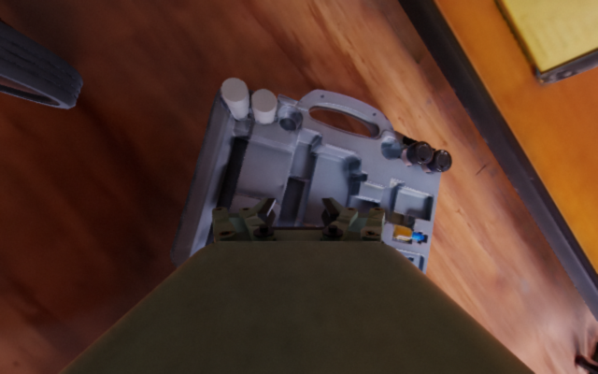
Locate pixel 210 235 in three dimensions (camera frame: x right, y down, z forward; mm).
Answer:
(-132, 72, 258)

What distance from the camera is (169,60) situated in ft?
0.981

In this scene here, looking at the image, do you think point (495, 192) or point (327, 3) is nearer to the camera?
point (327, 3)

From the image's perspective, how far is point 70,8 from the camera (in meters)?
0.274

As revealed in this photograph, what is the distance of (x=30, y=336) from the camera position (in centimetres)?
24.8

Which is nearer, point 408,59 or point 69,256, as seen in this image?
point 69,256

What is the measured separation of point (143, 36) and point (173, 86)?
9.3 centimetres

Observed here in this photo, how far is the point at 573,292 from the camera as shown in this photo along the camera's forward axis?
469 mm

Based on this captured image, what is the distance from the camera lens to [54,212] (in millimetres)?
259

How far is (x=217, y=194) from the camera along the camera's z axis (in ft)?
0.828

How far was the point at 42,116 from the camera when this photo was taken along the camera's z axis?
0.858 ft

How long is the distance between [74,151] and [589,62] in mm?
814

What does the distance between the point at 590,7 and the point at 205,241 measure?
2.121 ft

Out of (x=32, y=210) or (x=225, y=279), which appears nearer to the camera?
(x=225, y=279)

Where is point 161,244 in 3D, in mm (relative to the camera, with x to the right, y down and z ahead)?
(-227, 95, 285)

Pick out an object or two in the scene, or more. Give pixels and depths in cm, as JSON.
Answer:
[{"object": "white bottle", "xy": [238, 113], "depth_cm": 23.7}]

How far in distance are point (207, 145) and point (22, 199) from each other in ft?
0.981

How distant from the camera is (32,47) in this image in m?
0.172
